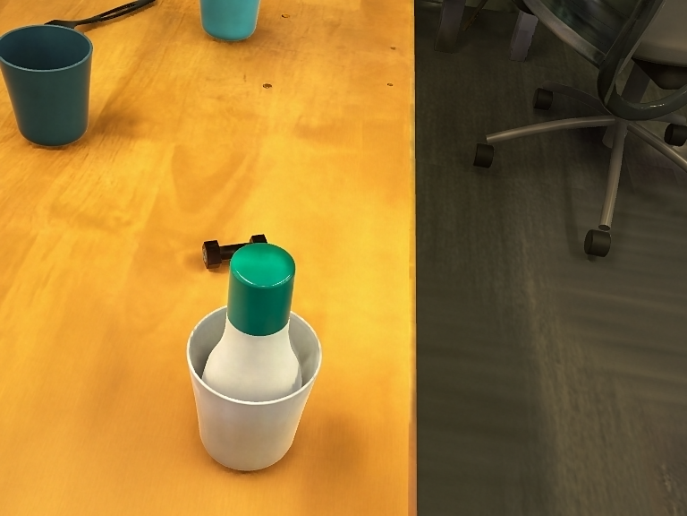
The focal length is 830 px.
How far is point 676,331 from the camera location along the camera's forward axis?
1.753 m

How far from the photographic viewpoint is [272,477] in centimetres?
51.4

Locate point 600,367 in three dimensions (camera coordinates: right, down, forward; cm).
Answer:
(51.1, 21.8, 164.5)

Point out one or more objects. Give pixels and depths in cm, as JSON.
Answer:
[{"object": "black utensil", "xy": [135, 5], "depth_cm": 92.7}, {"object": "dark teal cup", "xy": [57, 66], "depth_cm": 73.6}]

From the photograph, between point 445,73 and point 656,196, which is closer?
point 656,196

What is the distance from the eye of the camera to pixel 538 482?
4.677 feet

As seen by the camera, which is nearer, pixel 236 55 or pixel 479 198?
pixel 236 55

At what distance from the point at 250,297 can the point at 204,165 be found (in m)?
0.338

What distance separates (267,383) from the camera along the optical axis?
1.542ft

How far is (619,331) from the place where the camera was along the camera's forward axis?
1728 mm

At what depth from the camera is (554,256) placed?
1880 mm

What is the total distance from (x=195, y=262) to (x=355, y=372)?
0.158 meters

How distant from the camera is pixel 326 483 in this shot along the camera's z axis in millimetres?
516

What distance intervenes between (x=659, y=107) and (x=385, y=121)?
103.9 cm

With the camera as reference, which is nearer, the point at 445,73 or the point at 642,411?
the point at 642,411

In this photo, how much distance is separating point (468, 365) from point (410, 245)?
951mm

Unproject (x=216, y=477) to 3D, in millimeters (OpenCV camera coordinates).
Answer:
(-78, 135, 508)

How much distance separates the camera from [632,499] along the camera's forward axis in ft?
4.679
